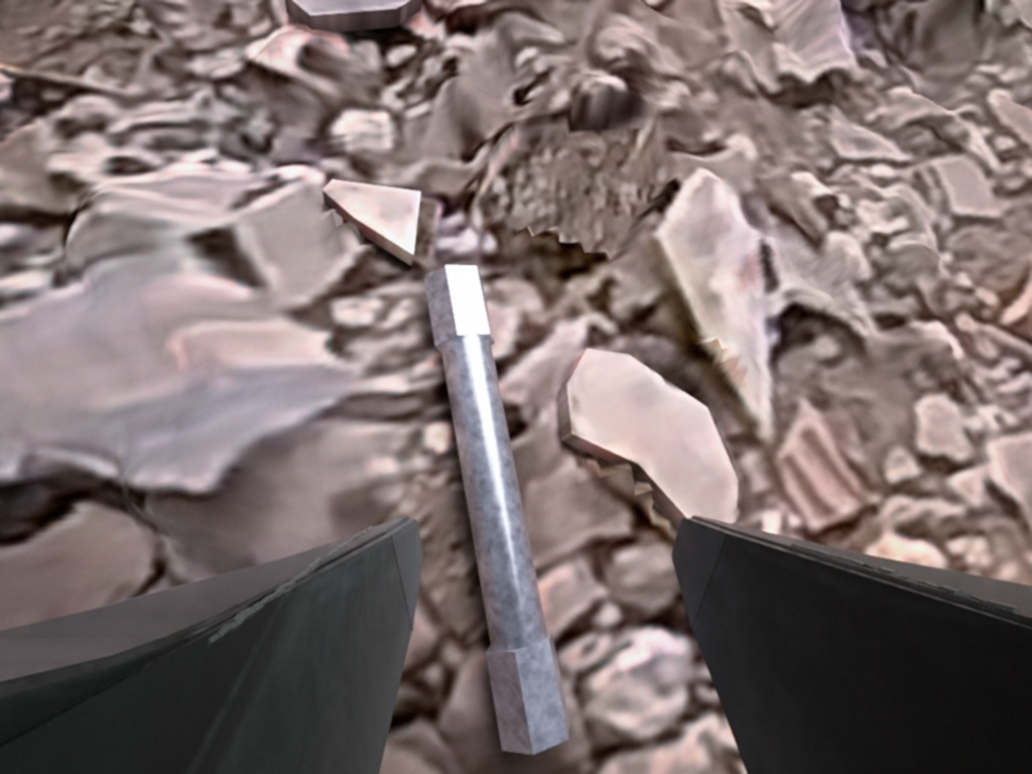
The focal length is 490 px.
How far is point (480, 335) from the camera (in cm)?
14.4
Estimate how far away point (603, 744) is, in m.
0.137
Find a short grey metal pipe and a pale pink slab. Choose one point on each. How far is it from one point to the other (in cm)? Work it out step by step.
Short grey metal pipe: at (510, 663), depth ≈ 12.0 cm
Pale pink slab: at (672, 429), depth ≈ 15.4 cm
Offset across the image ≈ 7.4 cm
Depth offset = 15.4 − 12.0 = 3.4 cm
Total distance = √(offset across the image² + depth offset²) = √(7.4² + 3.4²) = 8.1 cm
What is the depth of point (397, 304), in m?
0.157
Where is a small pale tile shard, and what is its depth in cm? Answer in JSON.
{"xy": [385, 226], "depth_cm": 15.4}
